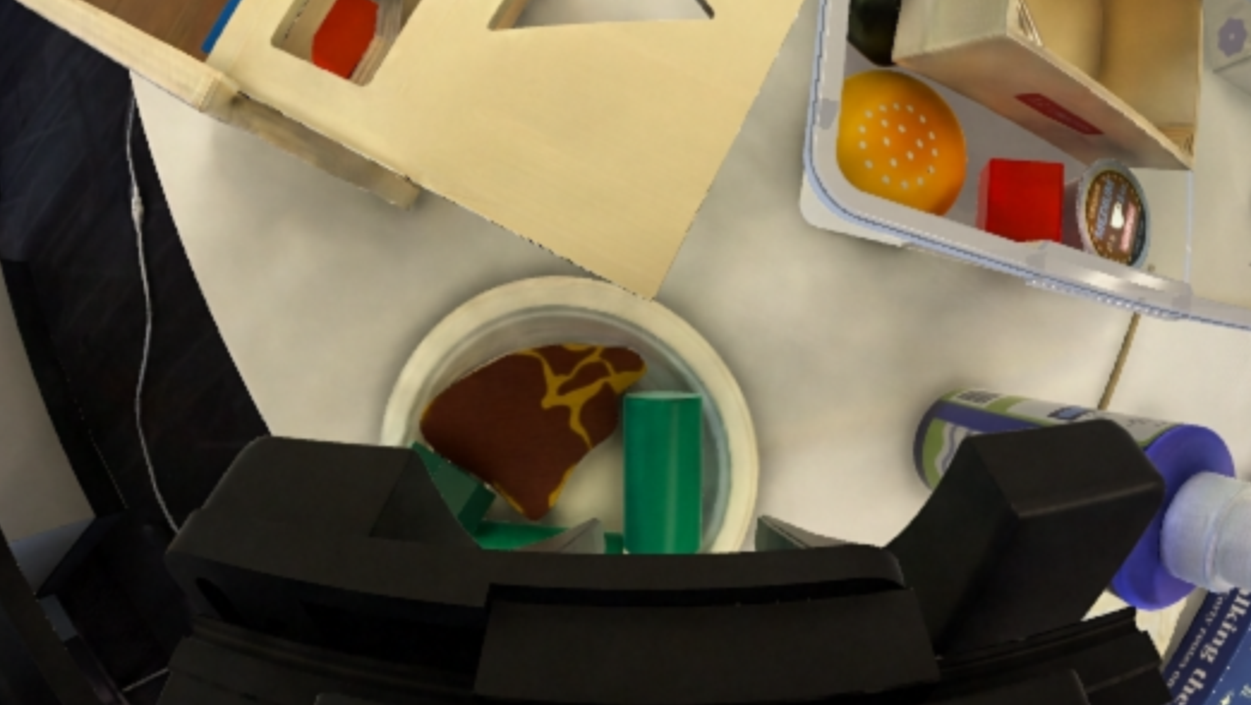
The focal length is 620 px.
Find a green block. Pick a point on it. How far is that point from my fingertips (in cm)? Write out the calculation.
Where the fingertips would meet: pixel (679, 530), depth ≈ 15.3 cm
Green block: pixel (650, 437), depth ≈ 21.2 cm
Ahead = object depth − fingertip depth = 21.2 − 15.3 = 5.9 cm
Right of the fingertips ≈ -0.8 cm
Down from the fingertips ≈ -1.1 cm
Distance = √(ahead² + right² + down²) = √(5.9² + (-0.8)² + (-1.1)²) = 6.1 cm
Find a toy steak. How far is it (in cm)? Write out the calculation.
Location: (554, 406)
Edges: (487, 362), (593, 448)
Apparent size = √((593 − 487)² + (448 − 362)²) = 136 px
Real size ≈ 5.3 cm
Distance from the camera = focal length × real size ÷ apparent size = 620 × 5.3 ÷ 136 = 24.2 cm
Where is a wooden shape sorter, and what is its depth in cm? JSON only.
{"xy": [463, 125], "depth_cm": 12.2}
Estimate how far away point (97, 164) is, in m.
1.019
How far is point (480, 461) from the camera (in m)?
0.229
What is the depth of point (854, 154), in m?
0.229
